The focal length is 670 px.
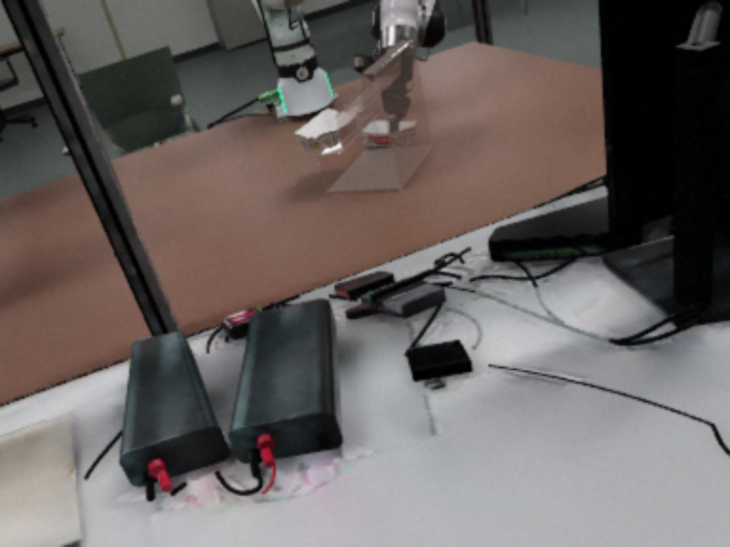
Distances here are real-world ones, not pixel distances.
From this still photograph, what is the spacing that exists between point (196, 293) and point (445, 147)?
0.653 m

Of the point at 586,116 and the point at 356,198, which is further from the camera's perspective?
the point at 586,116

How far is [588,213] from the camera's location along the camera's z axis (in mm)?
1016

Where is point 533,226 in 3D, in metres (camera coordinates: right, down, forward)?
(0.249, -0.069, 1.017)

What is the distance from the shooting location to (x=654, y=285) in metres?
0.862

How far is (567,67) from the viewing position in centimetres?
178.3

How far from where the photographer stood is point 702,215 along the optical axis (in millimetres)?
743

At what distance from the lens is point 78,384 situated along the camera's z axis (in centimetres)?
97.8

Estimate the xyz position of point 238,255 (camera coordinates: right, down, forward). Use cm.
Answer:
(-23.5, -3.4, 123.8)

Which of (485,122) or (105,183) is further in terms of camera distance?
(485,122)

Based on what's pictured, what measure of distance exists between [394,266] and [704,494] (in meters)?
0.570

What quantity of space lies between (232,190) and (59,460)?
845 millimetres

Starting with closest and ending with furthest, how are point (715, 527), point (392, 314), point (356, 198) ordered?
point (715, 527), point (392, 314), point (356, 198)

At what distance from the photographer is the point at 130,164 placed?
76.19 inches

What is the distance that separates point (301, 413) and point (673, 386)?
39.6 cm

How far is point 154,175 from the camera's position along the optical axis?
1.784 metres

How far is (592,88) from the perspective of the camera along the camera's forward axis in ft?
5.246
